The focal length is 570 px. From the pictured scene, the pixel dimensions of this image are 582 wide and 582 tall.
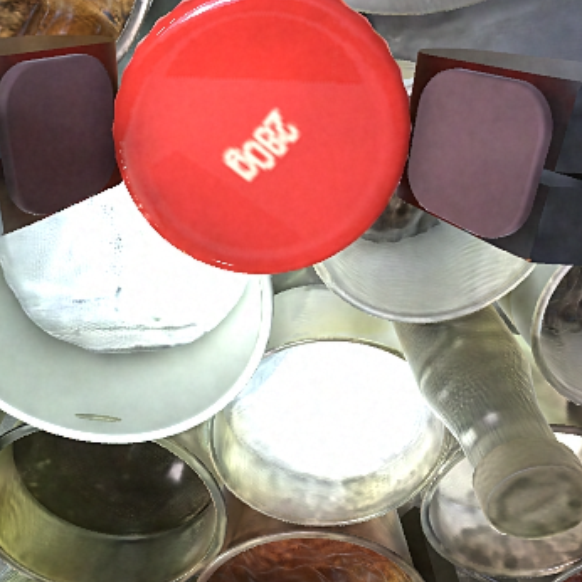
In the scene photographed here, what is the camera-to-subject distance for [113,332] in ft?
1.29

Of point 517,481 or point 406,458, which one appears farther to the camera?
point 406,458

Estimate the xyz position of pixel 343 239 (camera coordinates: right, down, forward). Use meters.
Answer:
(0.012, -0.012, 0.136)

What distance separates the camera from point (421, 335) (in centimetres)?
29.7

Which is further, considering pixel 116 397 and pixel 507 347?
pixel 116 397

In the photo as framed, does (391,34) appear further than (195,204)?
Yes

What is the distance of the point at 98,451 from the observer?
0.43 meters

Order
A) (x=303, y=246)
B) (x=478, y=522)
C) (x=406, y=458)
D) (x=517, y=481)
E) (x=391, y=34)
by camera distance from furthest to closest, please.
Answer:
(x=478, y=522) → (x=406, y=458) → (x=391, y=34) → (x=517, y=481) → (x=303, y=246)

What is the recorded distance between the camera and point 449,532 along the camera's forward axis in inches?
17.07

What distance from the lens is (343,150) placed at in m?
0.13

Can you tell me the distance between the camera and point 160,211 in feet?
0.43

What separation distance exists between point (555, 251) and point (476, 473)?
14.8 centimetres

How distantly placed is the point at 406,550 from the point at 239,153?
1.345 feet

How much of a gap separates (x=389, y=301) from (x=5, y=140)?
0.738ft

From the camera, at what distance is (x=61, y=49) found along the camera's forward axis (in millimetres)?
107

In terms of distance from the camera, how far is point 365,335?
0.35 m

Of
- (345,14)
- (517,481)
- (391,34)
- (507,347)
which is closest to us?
(345,14)

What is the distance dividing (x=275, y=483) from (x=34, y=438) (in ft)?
0.61

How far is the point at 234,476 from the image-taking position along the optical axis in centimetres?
39.6

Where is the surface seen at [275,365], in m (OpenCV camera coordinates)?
(-0.012, 0.051, 0.394)

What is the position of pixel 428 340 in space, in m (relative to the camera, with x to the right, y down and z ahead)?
(0.067, 0.024, 0.290)

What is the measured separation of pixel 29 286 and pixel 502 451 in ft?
0.99

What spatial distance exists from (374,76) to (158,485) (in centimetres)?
40.7
